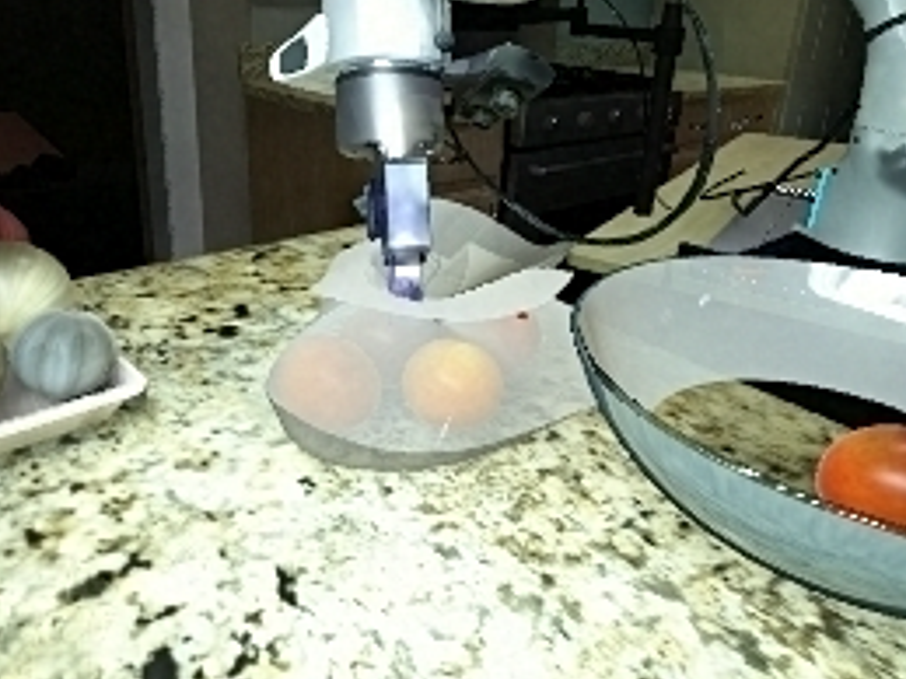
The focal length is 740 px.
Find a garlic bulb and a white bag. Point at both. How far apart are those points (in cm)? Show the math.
Garlic bulb: at (71, 355), depth: about 43.1 cm
White bag: at (487, 383), depth: about 43.5 cm
Gap across the image: about 24.2 cm
Depth gap = 43.5 - 43.1 = 0.4 cm
Straight-line distance = sqrt(gap across the image^2 + depth gap^2) = sqrt(24.2^2 + 0.4^2) = 24.2 cm
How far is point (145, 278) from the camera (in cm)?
67.8
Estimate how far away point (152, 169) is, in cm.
207.1
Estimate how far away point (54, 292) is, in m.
0.494
